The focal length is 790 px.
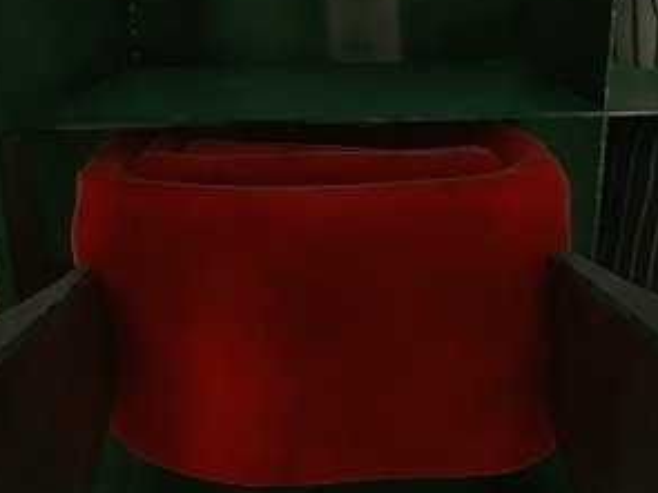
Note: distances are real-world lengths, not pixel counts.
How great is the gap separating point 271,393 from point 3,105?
0.239 feet

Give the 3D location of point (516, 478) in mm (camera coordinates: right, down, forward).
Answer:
(55, 67, 235)

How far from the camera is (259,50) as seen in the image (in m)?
0.213

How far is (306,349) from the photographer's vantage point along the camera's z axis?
13.3 centimetres

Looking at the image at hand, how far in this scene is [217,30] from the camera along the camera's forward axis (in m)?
0.211

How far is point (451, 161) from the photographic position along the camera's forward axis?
138 millimetres

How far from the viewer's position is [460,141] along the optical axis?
0.544 ft

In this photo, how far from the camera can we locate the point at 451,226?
0.127m

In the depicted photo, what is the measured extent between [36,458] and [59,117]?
7.4 centimetres

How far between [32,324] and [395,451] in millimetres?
65

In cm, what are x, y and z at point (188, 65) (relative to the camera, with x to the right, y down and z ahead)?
(-3.9, -5.0, 21.5)

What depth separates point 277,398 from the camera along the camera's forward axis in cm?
13.6

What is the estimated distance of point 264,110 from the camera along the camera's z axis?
0.161m

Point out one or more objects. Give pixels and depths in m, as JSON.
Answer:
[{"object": "red rolled underwear", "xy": [413, 315], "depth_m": 0.131}]

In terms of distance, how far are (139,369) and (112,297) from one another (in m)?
0.014
